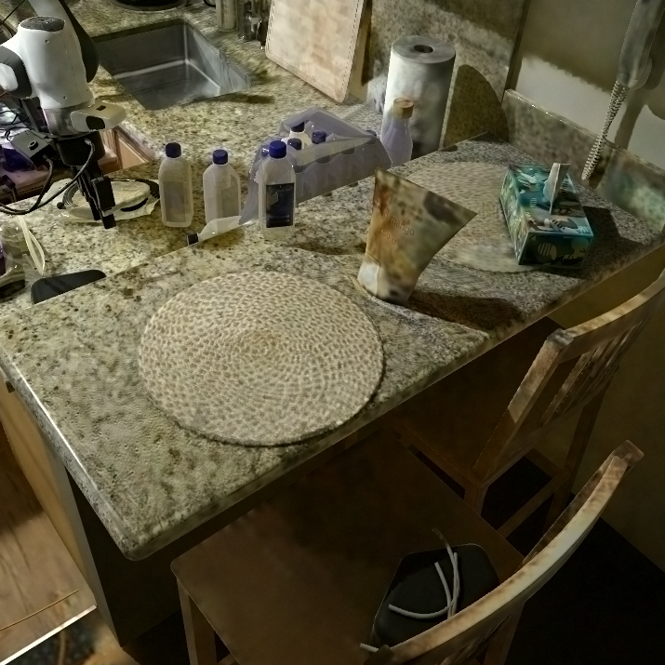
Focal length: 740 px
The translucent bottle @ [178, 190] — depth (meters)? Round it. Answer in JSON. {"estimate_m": 1.5}
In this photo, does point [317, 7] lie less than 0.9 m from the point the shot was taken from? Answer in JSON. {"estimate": false}
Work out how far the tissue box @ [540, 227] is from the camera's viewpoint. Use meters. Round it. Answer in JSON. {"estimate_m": 1.3}
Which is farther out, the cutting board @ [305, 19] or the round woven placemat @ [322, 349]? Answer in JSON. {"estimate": "cutting board"}
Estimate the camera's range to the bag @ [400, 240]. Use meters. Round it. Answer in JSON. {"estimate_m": 1.2}
